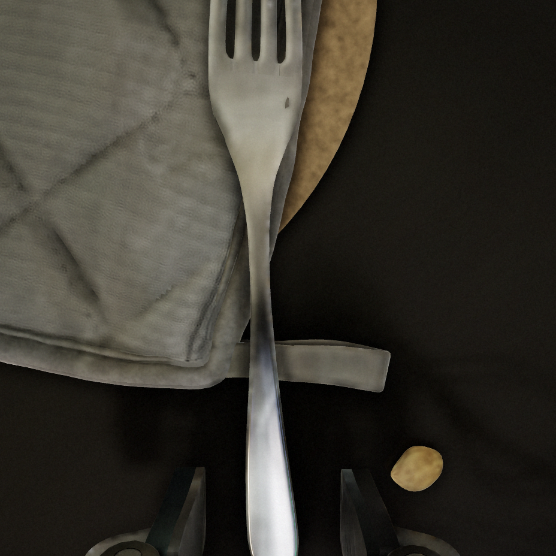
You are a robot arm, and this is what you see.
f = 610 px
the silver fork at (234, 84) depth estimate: 14.8 centimeters.
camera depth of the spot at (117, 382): 15.4 centimeters.
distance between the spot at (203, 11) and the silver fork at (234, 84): 1.9 centimeters.
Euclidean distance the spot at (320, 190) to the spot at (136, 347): 6.5 centimeters.
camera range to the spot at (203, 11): 14.5 centimeters.
